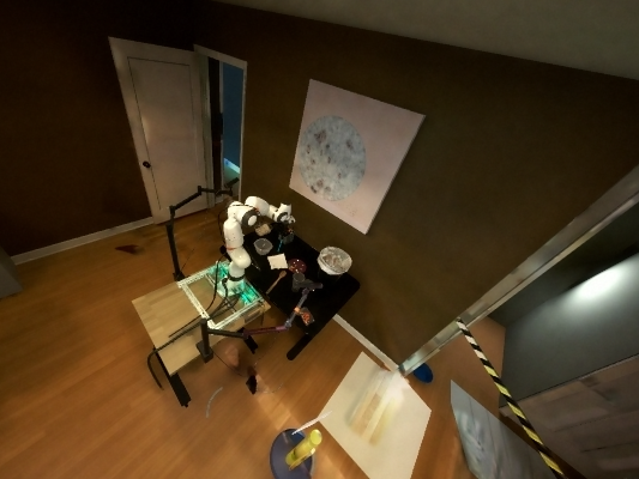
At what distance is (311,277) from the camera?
2.14m

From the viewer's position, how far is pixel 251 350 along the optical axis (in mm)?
2052

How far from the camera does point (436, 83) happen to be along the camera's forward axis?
1.38 metres

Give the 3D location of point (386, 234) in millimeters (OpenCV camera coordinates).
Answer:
(521, -46, 1918)

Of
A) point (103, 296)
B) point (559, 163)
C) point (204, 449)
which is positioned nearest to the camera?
point (559, 163)

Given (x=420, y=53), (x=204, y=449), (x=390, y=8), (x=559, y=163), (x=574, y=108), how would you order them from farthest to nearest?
(x=204, y=449)
(x=420, y=53)
(x=559, y=163)
(x=574, y=108)
(x=390, y=8)

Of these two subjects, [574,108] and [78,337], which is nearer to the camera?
[574,108]

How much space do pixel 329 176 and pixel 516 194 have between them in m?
1.19

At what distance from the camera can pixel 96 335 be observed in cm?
183.8

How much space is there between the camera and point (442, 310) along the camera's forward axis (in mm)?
1893

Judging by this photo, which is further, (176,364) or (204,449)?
(204,449)

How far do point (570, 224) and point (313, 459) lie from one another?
7.135 feet

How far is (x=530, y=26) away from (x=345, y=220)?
1445 mm

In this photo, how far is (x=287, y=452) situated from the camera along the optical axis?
166.3cm

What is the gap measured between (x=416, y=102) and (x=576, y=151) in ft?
2.58

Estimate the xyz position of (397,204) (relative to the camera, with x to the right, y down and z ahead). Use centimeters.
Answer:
(55.9, -26.6, 177.3)

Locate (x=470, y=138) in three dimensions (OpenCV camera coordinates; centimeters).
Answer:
(83.6, -57.4, 139.0)

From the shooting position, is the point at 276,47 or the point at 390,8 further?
the point at 276,47

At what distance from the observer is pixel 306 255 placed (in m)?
2.35

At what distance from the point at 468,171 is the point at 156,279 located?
300.4cm

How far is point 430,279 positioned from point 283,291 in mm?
1165

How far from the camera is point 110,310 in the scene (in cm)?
202.3

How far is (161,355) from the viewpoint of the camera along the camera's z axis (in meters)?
1.27
